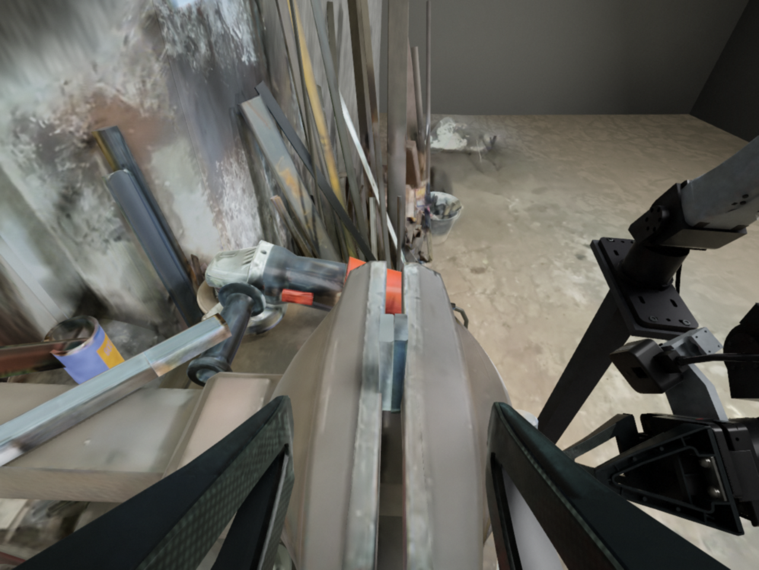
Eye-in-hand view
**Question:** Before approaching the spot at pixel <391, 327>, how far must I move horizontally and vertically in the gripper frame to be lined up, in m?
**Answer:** 0.001 m right and 0.021 m down

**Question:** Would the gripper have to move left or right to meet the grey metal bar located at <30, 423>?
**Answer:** left

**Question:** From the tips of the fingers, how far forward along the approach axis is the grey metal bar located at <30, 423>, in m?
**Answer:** 0.106 m

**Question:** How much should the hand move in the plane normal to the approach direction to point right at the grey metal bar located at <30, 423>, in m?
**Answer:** 0.251 m left and 0.121 m down

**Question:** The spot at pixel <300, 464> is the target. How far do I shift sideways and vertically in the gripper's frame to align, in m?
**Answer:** 0.047 m left and 0.095 m down

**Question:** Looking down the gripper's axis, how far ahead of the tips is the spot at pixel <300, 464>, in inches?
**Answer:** 2.4 in

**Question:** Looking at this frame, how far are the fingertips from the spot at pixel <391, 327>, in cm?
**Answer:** 8.4 cm

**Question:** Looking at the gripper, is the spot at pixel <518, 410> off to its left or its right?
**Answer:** right

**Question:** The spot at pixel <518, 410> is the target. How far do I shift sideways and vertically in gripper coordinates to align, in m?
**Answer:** 0.109 m right and 0.150 m down

